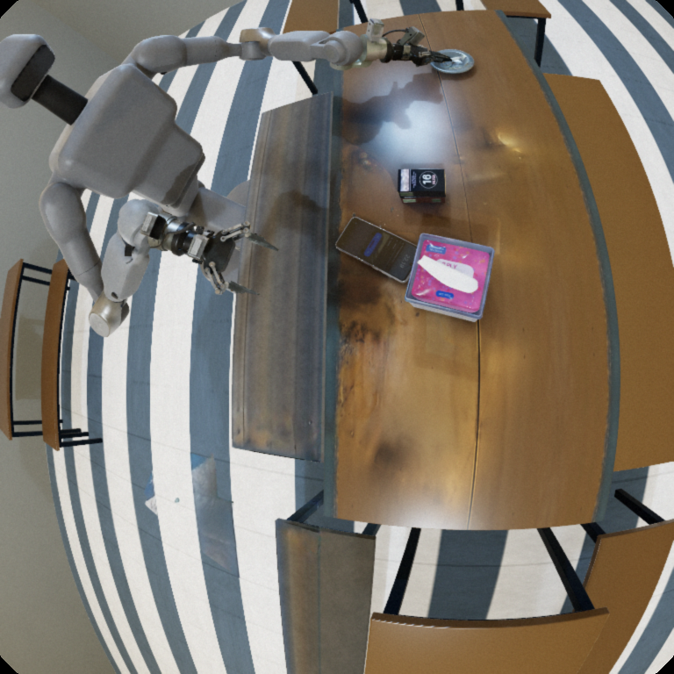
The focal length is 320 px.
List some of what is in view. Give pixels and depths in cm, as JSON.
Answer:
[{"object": "black smartphone", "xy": [392, 247], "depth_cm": 61.3}, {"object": "cigarette pack", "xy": [437, 187], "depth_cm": 55.3}, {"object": "grey-blue tissue box", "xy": [438, 307], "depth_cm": 50.4}]

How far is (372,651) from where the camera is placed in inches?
20.58

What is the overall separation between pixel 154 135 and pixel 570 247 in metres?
0.960

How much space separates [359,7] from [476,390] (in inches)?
73.55

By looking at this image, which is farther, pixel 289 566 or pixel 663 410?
pixel 289 566

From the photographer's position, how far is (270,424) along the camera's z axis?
1026 mm

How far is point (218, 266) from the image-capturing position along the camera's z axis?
0.558 m

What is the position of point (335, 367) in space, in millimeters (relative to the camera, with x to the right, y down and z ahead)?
(-3, 61, 639)

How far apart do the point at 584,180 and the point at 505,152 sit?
0.628 ft

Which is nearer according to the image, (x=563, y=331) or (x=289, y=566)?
(x=563, y=331)

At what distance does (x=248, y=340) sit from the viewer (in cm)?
109.0

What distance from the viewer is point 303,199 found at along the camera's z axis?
108.0cm

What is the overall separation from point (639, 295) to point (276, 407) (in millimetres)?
1236

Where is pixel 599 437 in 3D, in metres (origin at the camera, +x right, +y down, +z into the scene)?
(0.500, 0.191, 0.443)

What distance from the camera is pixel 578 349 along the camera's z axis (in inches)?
18.86

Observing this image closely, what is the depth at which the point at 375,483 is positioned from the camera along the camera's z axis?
58.5 centimetres

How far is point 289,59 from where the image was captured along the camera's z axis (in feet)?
2.029

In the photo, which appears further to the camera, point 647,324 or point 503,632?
point 647,324
